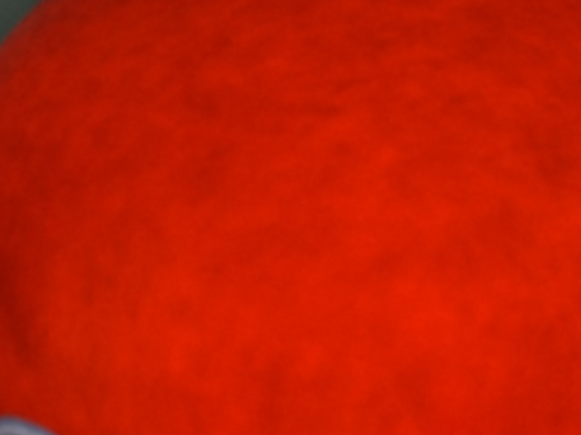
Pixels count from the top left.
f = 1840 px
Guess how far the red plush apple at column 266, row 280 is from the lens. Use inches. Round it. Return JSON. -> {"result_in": 4}
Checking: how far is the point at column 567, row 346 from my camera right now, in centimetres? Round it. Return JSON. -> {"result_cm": 10}
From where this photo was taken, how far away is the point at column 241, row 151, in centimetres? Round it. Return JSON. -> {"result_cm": 11}
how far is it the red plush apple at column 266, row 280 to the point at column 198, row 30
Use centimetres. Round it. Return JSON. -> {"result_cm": 2}
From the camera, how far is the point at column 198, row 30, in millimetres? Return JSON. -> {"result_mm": 116}
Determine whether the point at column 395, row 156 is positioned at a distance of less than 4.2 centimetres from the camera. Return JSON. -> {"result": false}
